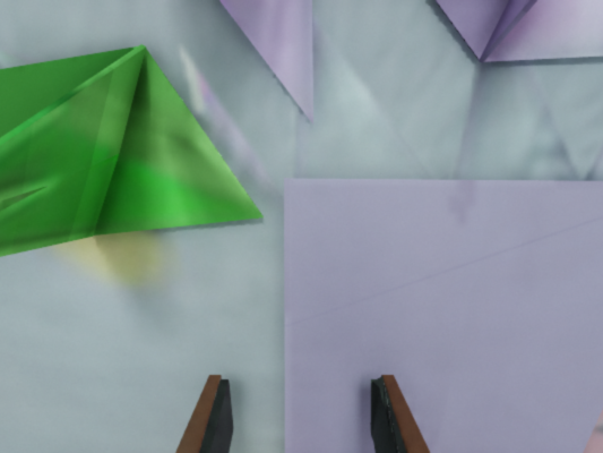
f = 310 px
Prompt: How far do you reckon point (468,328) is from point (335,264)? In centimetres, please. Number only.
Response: 6.5

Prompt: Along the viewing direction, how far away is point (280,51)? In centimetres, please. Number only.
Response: 9.5

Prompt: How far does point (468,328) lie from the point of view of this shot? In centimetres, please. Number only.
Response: 13.0

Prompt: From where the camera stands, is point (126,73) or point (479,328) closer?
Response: point (126,73)

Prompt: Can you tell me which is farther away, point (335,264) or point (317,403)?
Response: point (317,403)

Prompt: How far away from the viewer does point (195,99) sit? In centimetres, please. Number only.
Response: 10.1

